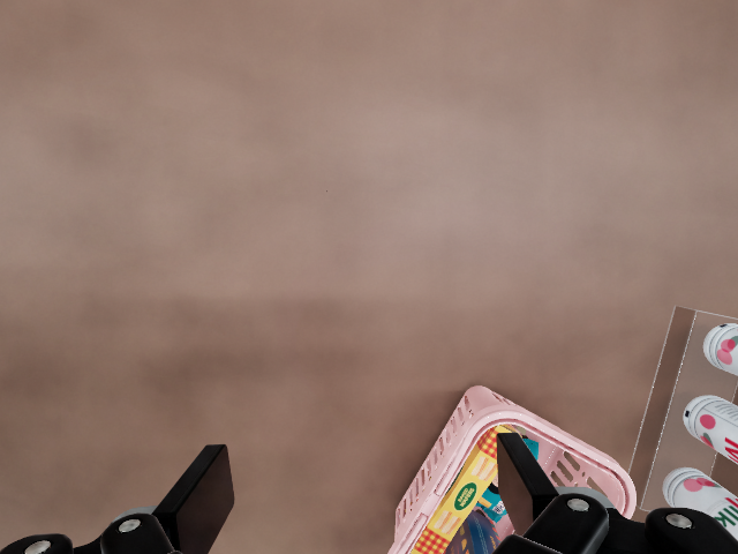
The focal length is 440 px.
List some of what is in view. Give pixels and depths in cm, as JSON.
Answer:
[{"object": "pink basket", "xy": [407, 530], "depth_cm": 49.9}]

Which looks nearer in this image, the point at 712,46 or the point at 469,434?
the point at 469,434

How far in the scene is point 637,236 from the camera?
1.991ft

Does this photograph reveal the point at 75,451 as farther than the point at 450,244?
Yes

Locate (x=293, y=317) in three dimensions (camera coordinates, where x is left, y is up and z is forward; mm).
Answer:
(107, -58, 631)

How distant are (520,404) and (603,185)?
0.326m

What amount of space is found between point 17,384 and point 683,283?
3.158 feet

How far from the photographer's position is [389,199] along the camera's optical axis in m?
0.611

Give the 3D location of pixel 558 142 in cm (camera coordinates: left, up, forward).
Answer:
(-25.7, 18.2, 59.8)

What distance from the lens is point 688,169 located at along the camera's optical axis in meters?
0.597

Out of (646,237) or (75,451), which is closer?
(646,237)

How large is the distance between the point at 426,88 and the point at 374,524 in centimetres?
62.8

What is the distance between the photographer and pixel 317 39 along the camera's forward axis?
1.948 ft

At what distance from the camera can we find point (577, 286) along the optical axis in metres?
0.616

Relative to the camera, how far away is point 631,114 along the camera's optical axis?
0.592 metres

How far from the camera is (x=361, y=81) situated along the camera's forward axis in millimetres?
597

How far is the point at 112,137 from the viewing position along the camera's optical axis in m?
0.613

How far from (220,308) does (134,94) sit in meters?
0.316
